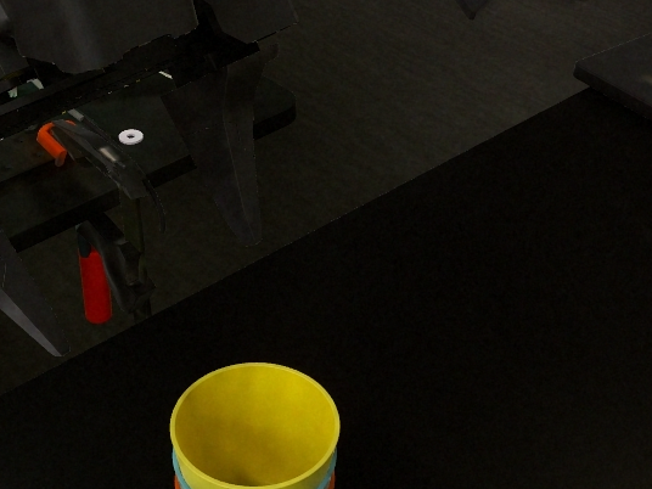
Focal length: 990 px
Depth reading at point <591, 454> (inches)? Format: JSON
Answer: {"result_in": 25}
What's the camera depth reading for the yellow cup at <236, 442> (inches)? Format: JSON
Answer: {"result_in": 20}
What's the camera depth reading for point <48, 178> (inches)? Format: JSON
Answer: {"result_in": 28}
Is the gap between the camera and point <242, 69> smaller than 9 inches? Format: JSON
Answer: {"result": false}
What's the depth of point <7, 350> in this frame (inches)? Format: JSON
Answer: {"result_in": 67}
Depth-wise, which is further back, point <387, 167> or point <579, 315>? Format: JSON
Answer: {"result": "point <387, 167>"}
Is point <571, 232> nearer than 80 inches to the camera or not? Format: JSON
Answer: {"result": true}
